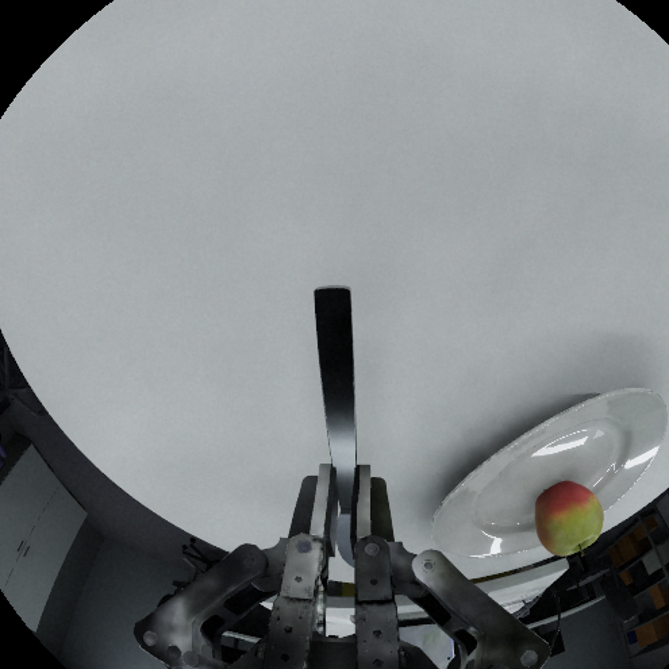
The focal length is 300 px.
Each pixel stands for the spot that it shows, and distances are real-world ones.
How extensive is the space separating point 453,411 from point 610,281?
13.8 centimetres

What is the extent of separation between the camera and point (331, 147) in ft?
0.40

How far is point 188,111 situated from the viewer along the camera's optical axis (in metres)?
0.11

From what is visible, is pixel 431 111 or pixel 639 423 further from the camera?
pixel 639 423

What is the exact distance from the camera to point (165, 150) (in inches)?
4.89

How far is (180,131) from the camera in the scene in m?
0.12

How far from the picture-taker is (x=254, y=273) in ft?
0.50

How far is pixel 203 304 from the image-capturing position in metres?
0.16

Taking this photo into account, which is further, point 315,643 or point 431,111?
point 431,111

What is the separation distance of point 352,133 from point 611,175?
0.488ft

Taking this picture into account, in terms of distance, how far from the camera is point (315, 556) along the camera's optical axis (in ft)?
0.25

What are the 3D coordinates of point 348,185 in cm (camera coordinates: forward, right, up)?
(12.9, 0.5, 7.0)

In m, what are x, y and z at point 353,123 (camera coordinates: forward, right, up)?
(0.115, 0.006, 0.098)

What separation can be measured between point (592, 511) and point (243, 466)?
0.30 m

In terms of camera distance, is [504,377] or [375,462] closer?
[504,377]

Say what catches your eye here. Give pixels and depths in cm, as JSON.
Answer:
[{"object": "apple", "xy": [575, 512], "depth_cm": 15.6}, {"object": "white plate", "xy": [481, 515], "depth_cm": 22.5}]

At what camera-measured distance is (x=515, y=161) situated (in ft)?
0.37

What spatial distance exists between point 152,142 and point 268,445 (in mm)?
216
